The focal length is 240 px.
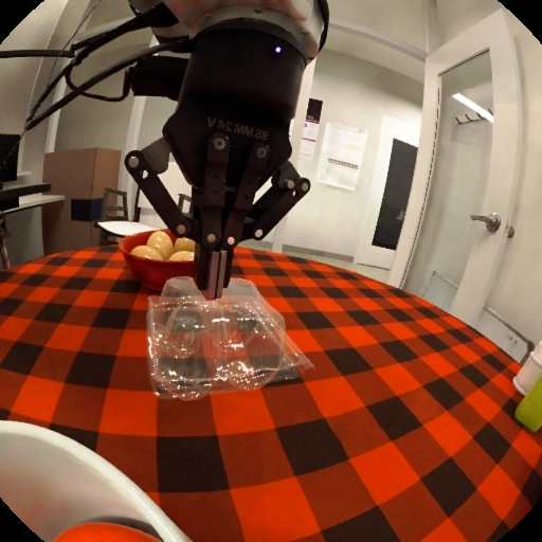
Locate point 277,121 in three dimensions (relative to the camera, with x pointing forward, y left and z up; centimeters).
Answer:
(13.4, -0.4, 9.5)

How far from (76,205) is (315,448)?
181.9 cm

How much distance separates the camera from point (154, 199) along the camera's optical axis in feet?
0.384

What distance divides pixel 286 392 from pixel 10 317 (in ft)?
1.036

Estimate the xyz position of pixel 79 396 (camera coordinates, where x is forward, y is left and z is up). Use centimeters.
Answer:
(12.4, 14.2, -9.3)

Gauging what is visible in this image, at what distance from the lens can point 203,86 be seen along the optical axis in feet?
0.315

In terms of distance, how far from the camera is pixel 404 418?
0.521 feet

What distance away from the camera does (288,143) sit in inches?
5.75

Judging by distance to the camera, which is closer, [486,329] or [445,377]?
[445,377]

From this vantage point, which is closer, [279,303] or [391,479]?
[391,479]

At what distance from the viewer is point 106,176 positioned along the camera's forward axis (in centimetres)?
131.1

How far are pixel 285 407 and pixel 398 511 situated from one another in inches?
4.62

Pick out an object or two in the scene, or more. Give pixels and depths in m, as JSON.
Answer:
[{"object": "clear plastic egg carton", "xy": [181, 366], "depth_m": 0.129}]

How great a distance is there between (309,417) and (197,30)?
0.281 metres

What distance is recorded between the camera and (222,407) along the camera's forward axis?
0.157 metres

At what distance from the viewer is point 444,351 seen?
26.0 centimetres

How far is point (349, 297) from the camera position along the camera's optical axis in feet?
1.273
